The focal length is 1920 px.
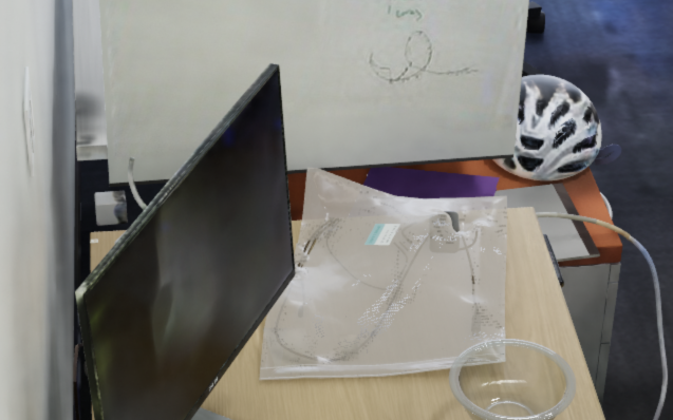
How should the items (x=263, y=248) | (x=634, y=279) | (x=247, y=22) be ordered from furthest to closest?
(x=634, y=279) → (x=247, y=22) → (x=263, y=248)

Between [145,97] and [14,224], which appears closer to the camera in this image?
[14,224]

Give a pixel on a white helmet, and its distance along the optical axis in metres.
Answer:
(557, 146), 3.454 metres

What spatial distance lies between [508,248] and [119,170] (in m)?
0.671

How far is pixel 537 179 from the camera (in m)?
3.482

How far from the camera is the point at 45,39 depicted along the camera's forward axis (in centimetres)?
335.1

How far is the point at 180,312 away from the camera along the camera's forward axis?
240.0 cm

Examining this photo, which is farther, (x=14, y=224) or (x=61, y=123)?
(x=61, y=123)

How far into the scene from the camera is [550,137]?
11.327 feet

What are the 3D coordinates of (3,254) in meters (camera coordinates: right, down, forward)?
(-0.380, 0.051, 2.195)

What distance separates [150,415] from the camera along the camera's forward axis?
2.378 meters

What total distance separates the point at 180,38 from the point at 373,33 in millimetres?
317

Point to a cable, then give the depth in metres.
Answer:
(612,227), 3.346 metres

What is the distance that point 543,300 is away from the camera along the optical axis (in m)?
2.972

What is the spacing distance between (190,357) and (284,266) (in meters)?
0.287

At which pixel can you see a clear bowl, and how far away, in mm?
(498, 402), 2769 mm

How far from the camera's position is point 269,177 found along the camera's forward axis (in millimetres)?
2586

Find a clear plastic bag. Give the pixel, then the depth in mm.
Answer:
(402, 307), 2916 mm

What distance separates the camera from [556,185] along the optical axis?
11.376 feet

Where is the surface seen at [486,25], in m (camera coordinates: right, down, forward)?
(0.248, -0.304, 3.175)

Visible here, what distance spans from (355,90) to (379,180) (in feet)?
0.965
